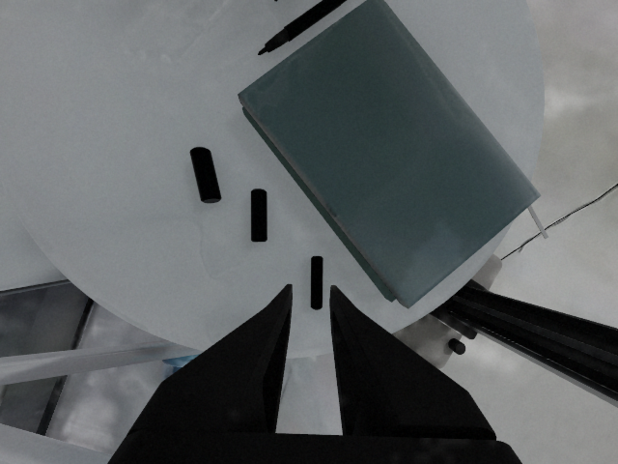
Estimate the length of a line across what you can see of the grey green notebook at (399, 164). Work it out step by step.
Physical span ≈ 21.3 cm
Edges: (306, 43), (470, 256)
Span in pixels = √((470 - 306)² + (256 - 43)²) = 269 px
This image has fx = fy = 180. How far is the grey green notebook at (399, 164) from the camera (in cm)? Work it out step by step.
Depth = focal length × physical span / span in pixels = 180 × 21.3 / 269 = 14.3 cm
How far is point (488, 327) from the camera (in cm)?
41.9
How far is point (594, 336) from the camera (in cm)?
29.5
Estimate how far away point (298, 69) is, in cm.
14.5
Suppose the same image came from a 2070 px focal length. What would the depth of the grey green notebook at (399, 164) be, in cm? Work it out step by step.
Depth = focal length × physical span / span in pixels = 2070 × 21.3 / 269 = 163.9 cm
